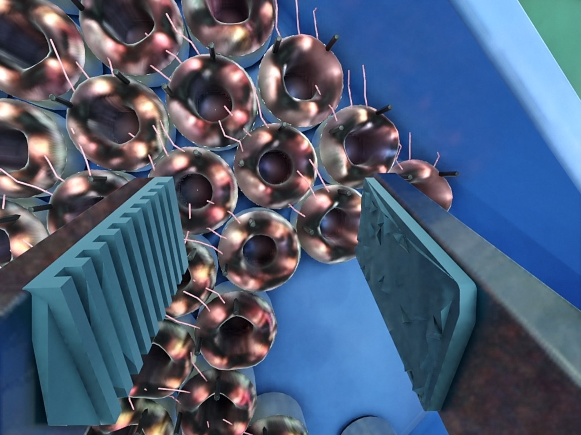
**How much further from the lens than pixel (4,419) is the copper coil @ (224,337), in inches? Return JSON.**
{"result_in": 4.3}

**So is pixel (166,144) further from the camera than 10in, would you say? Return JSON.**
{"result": false}

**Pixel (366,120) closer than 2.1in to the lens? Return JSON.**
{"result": false}

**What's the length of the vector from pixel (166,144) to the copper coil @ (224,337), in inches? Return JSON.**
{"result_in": 3.4}

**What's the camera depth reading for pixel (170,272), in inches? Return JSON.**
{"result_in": 2.6}

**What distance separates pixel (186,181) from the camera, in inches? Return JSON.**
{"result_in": 5.4}

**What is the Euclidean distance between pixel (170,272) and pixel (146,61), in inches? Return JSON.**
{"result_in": 3.3}

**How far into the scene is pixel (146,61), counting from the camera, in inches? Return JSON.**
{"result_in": 4.3}

